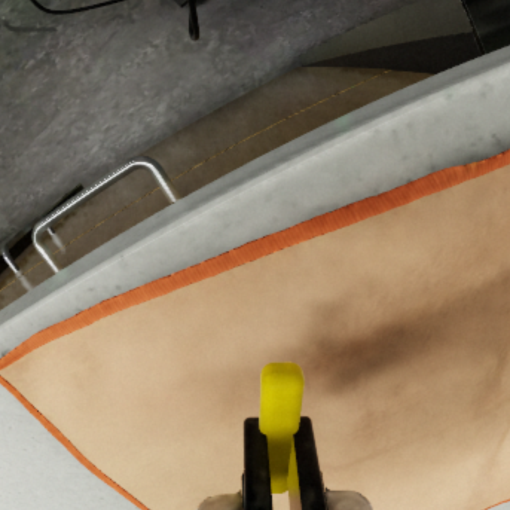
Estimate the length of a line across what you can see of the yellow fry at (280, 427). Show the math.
Actual size ≈ 1.1 cm
Opposite edges: (258, 426), (298, 428)
Size in pixels = √((298 − 258)² + (428 − 426)²) = 40 px
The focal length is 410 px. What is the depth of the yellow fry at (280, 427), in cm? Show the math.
Depth = focal length × actual size / size in pixels = 410 × 1.1 / 40 = 11.3 cm
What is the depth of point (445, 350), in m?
0.153
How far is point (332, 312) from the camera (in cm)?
13.9
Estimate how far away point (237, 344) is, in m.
0.150
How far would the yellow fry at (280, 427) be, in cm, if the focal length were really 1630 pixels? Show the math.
Depth = focal length × actual size / size in pixels = 1630 × 1.1 / 40 = 44.8 cm
